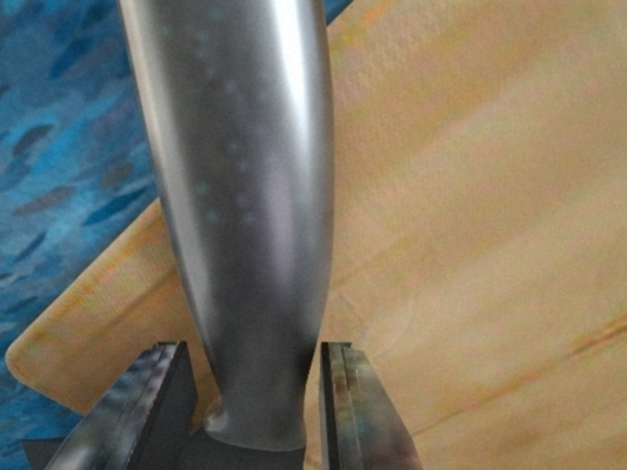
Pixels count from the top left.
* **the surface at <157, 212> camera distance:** 9.8 centimetres
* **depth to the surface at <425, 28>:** 7.9 centimetres
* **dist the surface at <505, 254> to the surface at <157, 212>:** 10.5 centimetres
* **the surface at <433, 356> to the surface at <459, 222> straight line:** 5.4 centimetres
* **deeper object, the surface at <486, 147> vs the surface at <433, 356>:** the surface at <433, 356>
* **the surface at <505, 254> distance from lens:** 10.8 centimetres
